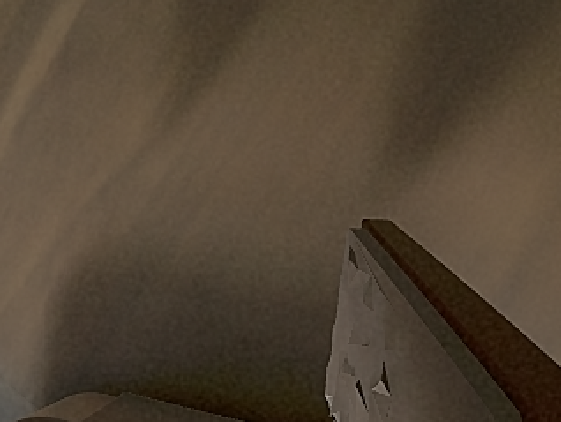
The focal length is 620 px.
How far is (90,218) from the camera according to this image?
129mm

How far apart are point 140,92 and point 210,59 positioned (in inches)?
0.66

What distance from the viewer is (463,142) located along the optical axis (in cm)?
11.5

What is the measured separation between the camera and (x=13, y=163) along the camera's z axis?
0.13 m

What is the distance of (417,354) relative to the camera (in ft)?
0.15

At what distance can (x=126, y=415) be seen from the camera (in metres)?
0.11

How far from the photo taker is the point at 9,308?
0.437ft

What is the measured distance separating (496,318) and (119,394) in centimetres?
10.3

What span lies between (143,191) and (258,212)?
0.03 m

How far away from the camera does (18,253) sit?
0.13m

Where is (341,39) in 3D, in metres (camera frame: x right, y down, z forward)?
(0.012, -0.034, 0.119)

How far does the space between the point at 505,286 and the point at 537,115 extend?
0.109ft

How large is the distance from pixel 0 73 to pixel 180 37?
0.150 feet

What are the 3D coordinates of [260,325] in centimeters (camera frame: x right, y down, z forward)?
(-0.4, 2.3, 12.3)

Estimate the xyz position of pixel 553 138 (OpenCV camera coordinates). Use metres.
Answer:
(0.053, -0.014, 0.112)

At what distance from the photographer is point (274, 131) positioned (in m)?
0.12

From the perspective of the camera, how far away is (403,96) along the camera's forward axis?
117 millimetres

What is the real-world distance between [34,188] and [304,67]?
0.215ft
